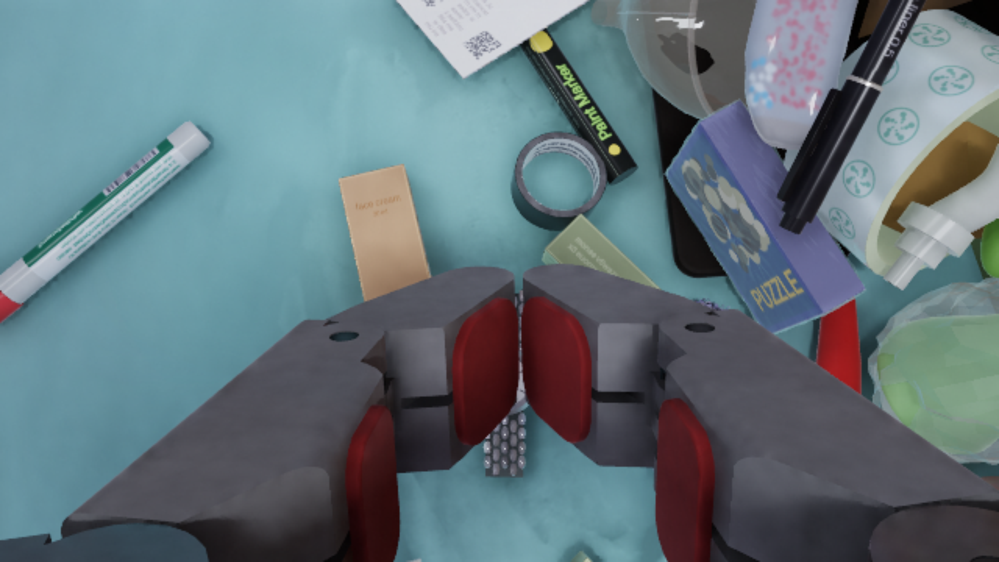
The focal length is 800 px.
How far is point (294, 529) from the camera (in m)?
0.114
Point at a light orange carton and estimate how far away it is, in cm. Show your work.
Location: (376, 208)
Endpoints: (351, 239), (419, 224)
Size in pixels = √((419 − 351)² + (239 − 224)²) = 70 px
True size ≈ 2.8 cm
Distance from the camera = focal length × true size / size in pixels = 800 × 2.8 / 70 = 32.0 cm
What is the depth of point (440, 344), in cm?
16.9
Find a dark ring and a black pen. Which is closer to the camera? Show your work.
Dark ring: at (553, 142), depth ≈ 34.0 cm
Black pen: at (821, 153), depth ≈ 25.7 cm
Depths: 25.7 < 34.0
Closer: black pen
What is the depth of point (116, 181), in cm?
33.0
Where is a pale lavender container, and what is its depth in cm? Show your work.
Location: (814, 46)
Endpoints: (744, 56), (837, 78)
Size in pixels = √((837 − 744)² + (78 − 56)²) = 96 px
True size ≈ 3.1 cm
Distance from the camera = focal length × true size / size in pixels = 800 × 3.1 / 96 = 25.8 cm
